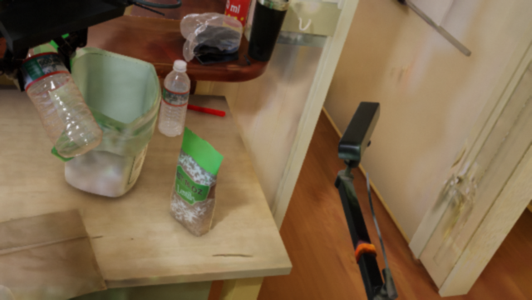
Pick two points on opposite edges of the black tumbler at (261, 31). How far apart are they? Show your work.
Actual size ≈ 7.5 cm
Edges: (251, 28), (278, 36)
Size in the image = √((278 − 251)² + (36 − 28)²) = 28 px
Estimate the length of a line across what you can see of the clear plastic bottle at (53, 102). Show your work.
Actual size ≈ 6.2 cm
Edges: (37, 112), (78, 89)
Size in the image = √((78 − 37)² + (112 − 89)²) = 47 px
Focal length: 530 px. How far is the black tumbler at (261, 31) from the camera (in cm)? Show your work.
Depth = focal length × actual size / size in the image = 530 × 7.5 / 28 = 142.0 cm
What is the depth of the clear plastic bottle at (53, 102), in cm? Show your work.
Depth = focal length × actual size / size in the image = 530 × 6.2 / 47 = 69.9 cm
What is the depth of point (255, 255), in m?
1.075
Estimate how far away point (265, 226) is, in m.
1.151
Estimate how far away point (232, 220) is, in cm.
114.1
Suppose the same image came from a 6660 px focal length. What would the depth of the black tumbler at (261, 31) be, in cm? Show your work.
Depth = focal length × actual size / size in the image = 6660 × 7.5 / 28 = 1783.9 cm
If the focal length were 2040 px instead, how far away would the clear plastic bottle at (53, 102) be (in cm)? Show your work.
Depth = focal length × actual size / size in the image = 2040 × 6.2 / 47 = 269.1 cm
